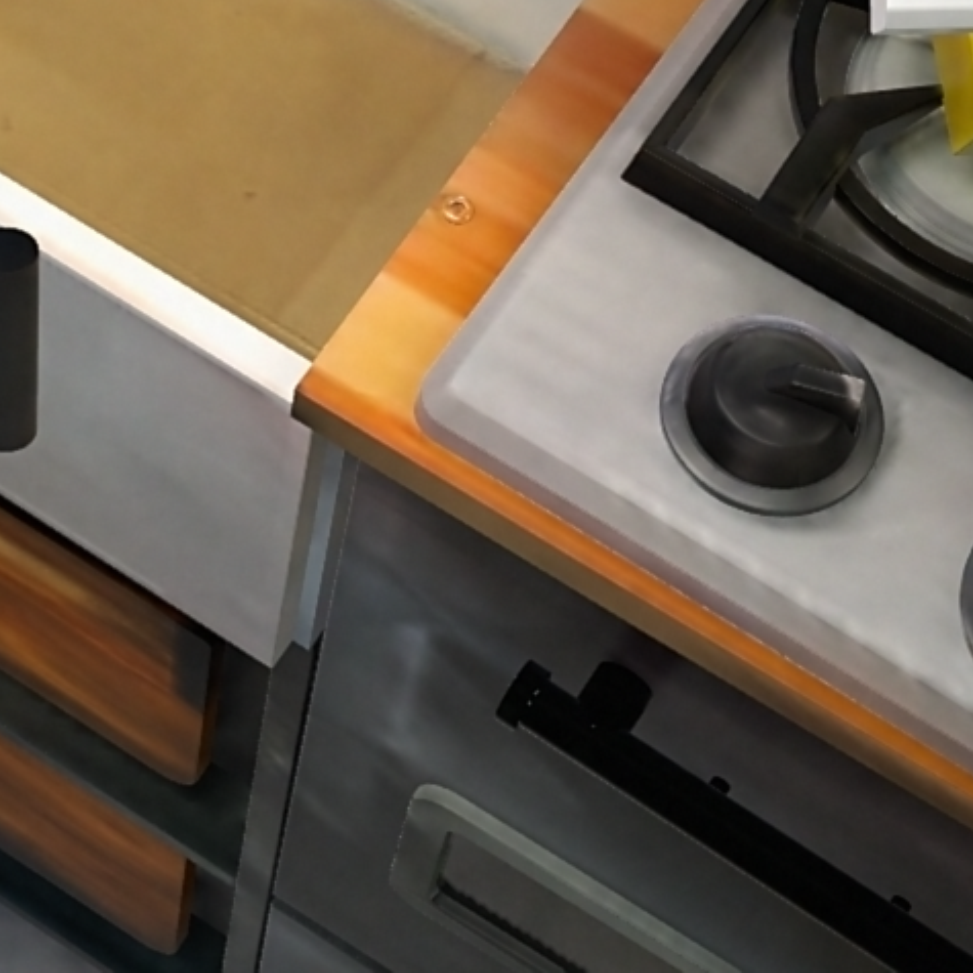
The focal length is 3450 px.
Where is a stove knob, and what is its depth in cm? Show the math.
Position in the image: (775, 406)
Edge pixels: (708, 346), (838, 469)
Size in pixels = √((838 − 708)² + (469 − 346)²) = 179 px
Actual size ≈ 3.9 cm
Depth = focal length × actual size ÷ size in pixels = 3450 × 3.9 ÷ 179 = 75.2 cm
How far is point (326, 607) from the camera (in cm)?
91.2
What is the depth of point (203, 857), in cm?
110.4
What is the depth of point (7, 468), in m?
0.927
